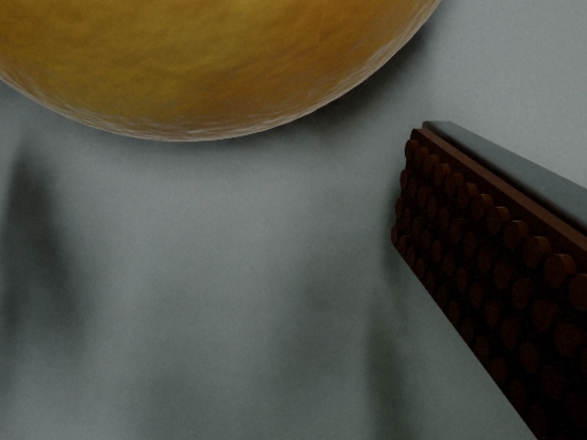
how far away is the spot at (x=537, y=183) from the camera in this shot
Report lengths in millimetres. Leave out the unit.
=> 71
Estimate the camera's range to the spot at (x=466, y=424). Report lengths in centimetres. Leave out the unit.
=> 12
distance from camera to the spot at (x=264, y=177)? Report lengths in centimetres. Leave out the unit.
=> 12
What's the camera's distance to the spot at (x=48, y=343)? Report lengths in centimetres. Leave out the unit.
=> 11
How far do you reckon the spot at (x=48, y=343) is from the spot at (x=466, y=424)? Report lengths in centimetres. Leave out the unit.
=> 8
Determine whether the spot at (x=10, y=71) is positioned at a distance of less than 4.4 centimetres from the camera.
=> no
